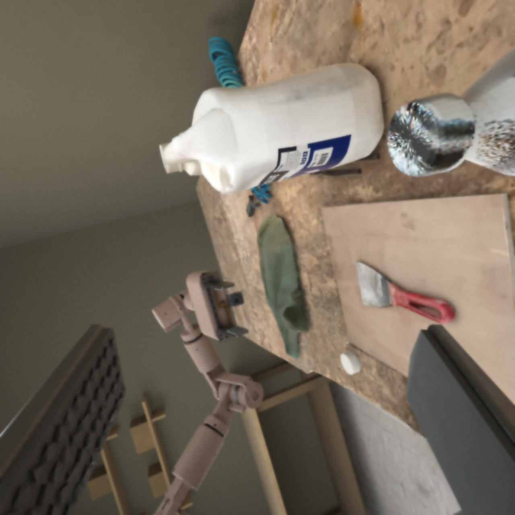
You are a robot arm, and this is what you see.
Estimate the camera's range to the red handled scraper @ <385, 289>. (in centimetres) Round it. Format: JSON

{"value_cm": 56}

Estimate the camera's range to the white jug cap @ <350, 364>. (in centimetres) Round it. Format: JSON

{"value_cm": 74}

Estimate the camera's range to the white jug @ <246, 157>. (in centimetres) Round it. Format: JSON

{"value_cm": 41}

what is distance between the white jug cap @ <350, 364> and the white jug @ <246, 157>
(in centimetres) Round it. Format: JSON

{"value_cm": 52}

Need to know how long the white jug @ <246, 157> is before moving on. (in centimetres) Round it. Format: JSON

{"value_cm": 29}

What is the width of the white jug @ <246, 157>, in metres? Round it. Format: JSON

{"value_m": 0.13}

